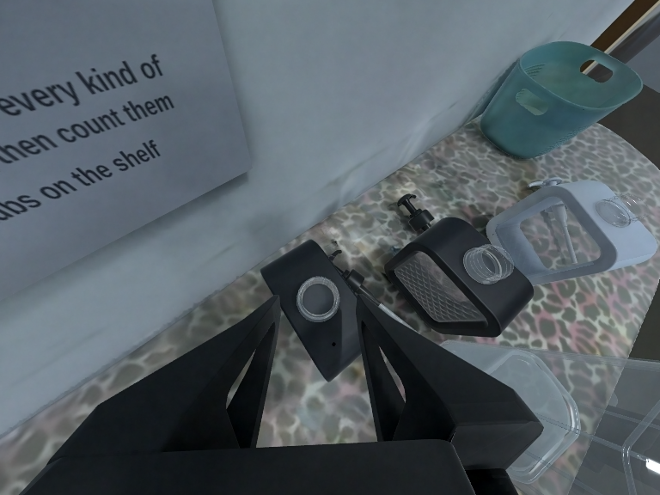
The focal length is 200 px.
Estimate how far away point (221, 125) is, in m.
0.10
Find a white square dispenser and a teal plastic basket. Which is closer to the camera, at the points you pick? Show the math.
White square dispenser: at (612, 238), depth ≈ 18.1 cm
Teal plastic basket: at (530, 124), depth ≈ 31.6 cm
Depths: 18.1 < 31.6
Answer: white square dispenser
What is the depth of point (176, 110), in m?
0.09
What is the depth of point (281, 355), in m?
0.22
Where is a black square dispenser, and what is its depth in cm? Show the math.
Location: (332, 322)
Edge pixels: (288, 251), (354, 360)
Span in pixels = √((354 - 288)² + (360 - 251)²) = 127 px
True span ≈ 9.3 cm
Distance from the camera = focal length × true span / span in pixels = 200 × 9.3 / 127 = 14.6 cm
